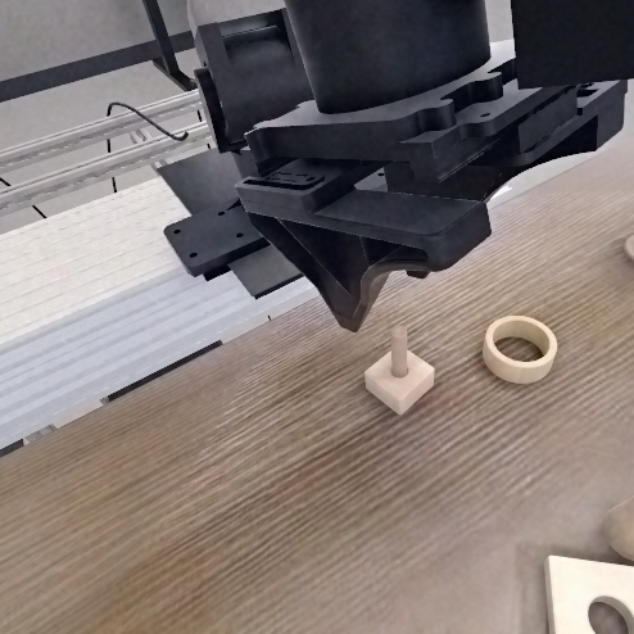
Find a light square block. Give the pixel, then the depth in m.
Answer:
[408, 392], 0.257 m

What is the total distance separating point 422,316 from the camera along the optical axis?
1.035 ft

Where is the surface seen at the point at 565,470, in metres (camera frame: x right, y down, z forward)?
(0.125, 0.077, 0.230)

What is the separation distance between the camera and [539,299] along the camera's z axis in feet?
1.020

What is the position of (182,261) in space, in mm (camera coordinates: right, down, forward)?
(-103, -43, 376)

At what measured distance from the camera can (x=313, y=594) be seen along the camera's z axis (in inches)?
8.26

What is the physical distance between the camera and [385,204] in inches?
5.37

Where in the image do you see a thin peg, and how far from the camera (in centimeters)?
(398, 353), 25.0 centimeters

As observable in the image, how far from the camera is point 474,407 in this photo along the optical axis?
26.2 cm

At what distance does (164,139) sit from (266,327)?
36.3 centimetres

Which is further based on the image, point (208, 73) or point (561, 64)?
point (208, 73)

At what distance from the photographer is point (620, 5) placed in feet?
0.199

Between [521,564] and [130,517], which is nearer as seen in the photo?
[521,564]

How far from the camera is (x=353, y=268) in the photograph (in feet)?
0.606

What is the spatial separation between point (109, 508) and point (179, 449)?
43 millimetres

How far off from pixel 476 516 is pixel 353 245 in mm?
145

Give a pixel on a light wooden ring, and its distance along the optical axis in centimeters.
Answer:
(534, 372), 26.0 centimeters

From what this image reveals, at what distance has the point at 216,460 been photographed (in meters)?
0.264

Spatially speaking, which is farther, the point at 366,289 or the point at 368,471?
the point at 368,471

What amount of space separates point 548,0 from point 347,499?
220 mm
